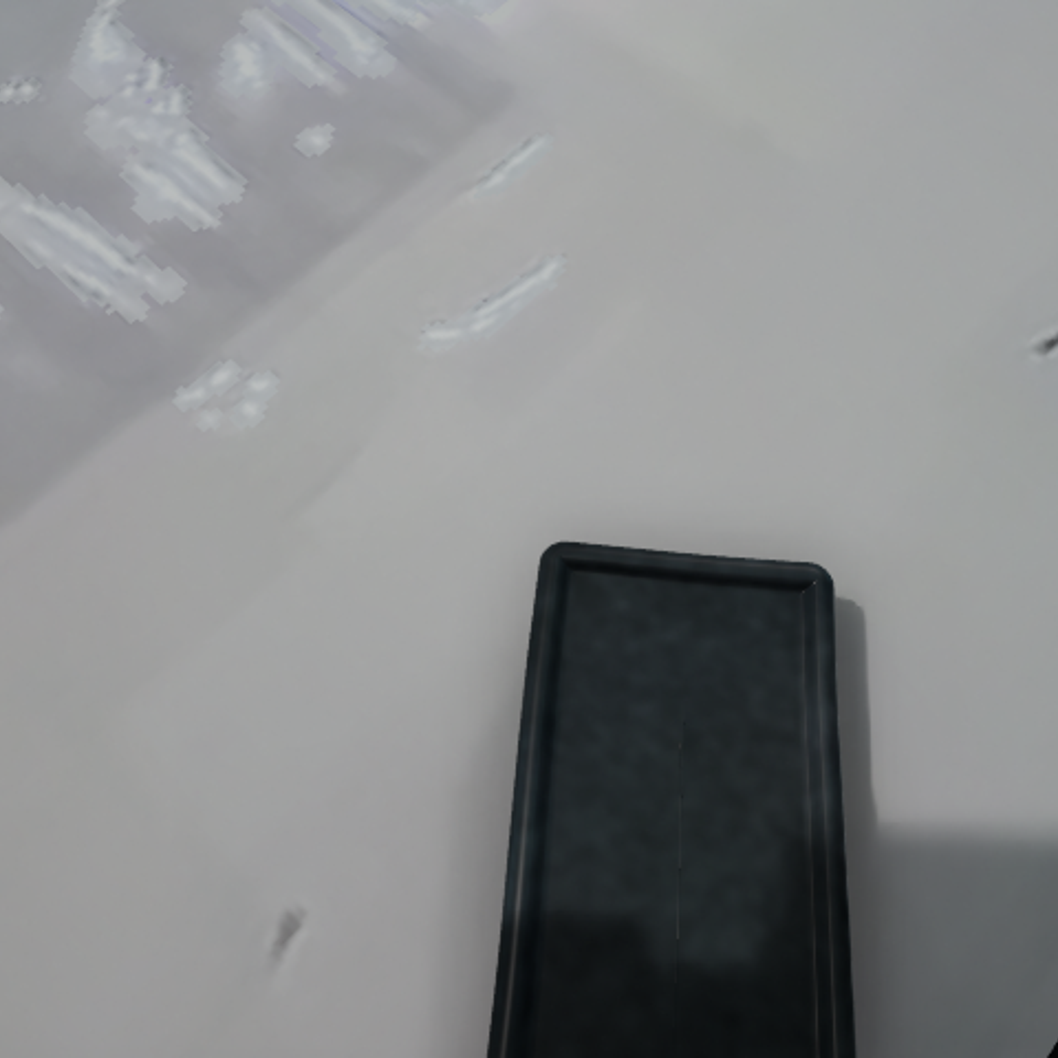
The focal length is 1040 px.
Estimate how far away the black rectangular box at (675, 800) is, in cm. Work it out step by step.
Physical span ≈ 4.9 cm
Opposite edges: (513, 800), (843, 800)
Span in the image = 843 − 513 = 330 px
Distance from the camera = focal length × physical span ÷ span in the image = 1040 × 4.9 ÷ 330 = 15.4 cm
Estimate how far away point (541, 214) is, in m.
0.23
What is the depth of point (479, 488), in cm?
20.6
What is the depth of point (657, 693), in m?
0.16
